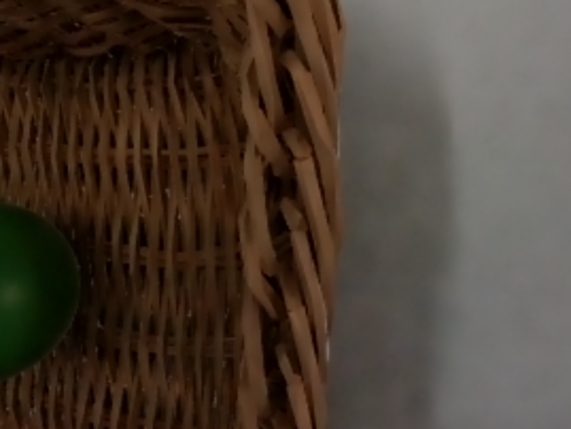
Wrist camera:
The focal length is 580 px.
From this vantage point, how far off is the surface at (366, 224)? Approx. 15.1 cm.
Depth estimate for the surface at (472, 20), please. Approx. 13.3 cm.
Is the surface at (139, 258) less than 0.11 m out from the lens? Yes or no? No.
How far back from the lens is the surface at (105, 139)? Approx. 15.3 cm.
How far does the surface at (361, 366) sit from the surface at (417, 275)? Approx. 3.0 cm.
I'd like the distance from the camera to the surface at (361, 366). Approx. 15.8 cm.
